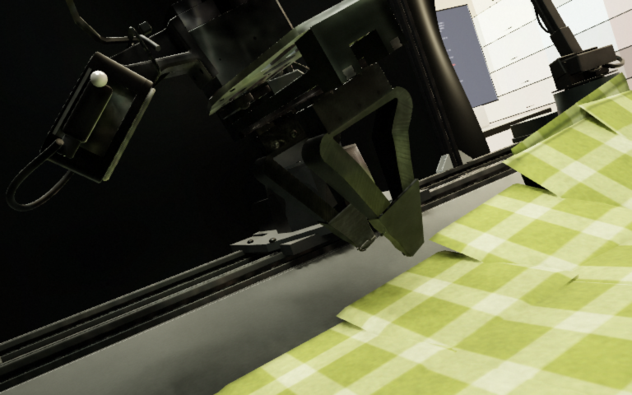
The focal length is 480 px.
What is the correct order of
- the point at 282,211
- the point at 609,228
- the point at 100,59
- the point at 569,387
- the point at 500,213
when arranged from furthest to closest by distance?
the point at 282,211 > the point at 500,213 > the point at 609,228 > the point at 100,59 > the point at 569,387

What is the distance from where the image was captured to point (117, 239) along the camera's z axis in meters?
0.661

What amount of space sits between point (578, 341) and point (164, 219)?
0.615 meters

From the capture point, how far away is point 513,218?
0.277 metres

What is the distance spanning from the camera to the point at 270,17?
227mm

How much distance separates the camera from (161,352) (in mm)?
355

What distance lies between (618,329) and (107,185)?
62.1 centimetres

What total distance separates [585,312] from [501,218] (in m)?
0.105

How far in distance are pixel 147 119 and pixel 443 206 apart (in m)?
0.425

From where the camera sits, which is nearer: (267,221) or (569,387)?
(569,387)

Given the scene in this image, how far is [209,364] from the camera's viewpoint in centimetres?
28.9

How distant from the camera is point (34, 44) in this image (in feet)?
2.023

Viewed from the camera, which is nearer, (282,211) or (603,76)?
(282,211)

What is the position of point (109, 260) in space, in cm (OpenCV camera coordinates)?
(-28.1, 8.6, 66.1)

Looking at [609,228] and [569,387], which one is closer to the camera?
[569,387]

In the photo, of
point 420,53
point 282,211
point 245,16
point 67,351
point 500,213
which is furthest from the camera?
point 420,53

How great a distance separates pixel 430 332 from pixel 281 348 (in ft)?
0.329

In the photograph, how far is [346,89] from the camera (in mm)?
205

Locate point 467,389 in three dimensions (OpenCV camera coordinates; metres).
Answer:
(0.048, 0.062, 0.155)

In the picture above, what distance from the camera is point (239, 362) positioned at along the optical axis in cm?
27.4

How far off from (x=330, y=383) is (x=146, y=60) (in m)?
0.159

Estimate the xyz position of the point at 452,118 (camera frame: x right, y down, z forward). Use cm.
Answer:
(24.7, -14.2, 87.8)

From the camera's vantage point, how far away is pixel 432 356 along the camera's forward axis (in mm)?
184
